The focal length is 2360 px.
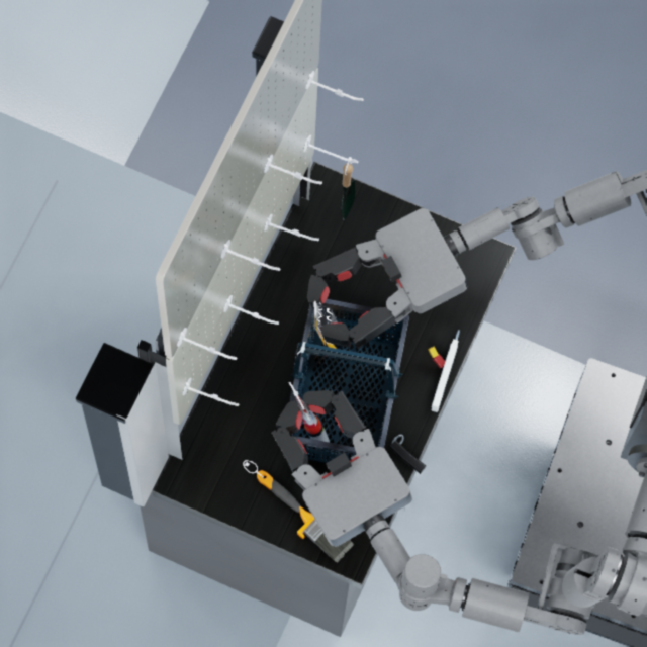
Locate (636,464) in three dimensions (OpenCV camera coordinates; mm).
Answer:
(533, 240, 4016)

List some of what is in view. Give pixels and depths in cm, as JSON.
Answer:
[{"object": "dark blue crate", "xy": [302, 376], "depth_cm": 449.3}]

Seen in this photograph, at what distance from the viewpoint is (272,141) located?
4.021 meters

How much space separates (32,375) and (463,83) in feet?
4.064

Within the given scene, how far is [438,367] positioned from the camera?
467.8 centimetres

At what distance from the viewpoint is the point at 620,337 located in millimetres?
5426

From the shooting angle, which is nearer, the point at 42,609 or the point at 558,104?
the point at 42,609

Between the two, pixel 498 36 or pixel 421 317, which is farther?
pixel 498 36

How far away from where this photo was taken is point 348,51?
18.513 feet

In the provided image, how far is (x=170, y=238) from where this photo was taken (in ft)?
17.970

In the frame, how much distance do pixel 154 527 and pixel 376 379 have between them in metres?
0.645

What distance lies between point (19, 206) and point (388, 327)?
133.7 cm

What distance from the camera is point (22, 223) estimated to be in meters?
5.480

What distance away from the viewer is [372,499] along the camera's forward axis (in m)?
4.320

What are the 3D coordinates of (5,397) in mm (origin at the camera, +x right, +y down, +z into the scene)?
(-720, 168, 5343)

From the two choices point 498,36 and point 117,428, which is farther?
point 498,36

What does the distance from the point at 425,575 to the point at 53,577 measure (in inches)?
51.30

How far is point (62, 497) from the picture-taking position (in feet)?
17.294
